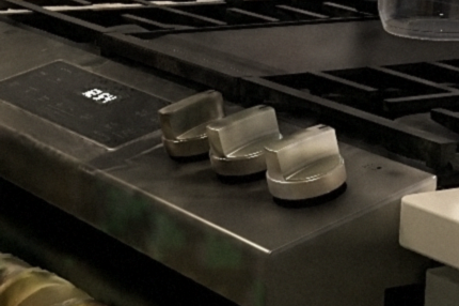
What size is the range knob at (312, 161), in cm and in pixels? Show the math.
Physical size: about 5.0 cm
Endpoints: (265, 176), (339, 153)
Size in pixels = sqrt((339 - 265)^2 + (176 - 153)^2) = 77 px
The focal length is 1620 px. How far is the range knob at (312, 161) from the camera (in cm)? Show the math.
Distance = focal length * physical size / size in pixels = 1620 * 5.0 / 77 = 105.2 cm
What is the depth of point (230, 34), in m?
1.498
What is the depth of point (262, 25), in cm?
154.7
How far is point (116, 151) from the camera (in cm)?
120.6
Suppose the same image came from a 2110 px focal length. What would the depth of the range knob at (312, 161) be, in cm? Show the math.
Distance = focal length * physical size / size in pixels = 2110 * 5.0 / 77 = 137.0 cm
